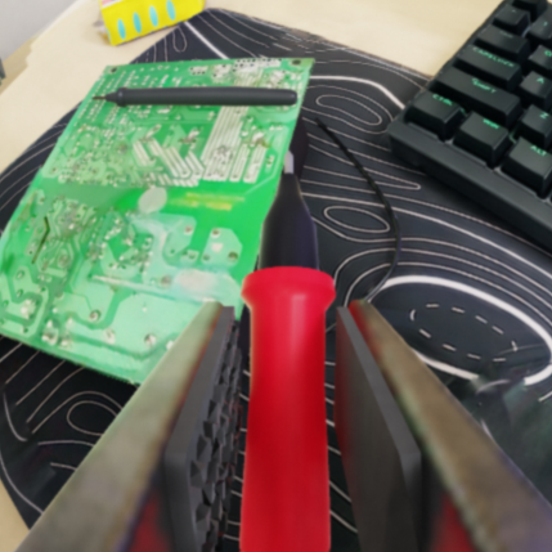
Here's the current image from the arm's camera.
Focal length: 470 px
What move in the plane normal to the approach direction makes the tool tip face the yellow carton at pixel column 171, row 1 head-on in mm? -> left by 81, up by 166
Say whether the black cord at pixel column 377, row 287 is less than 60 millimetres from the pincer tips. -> No.
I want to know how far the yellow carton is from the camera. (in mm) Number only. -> 315
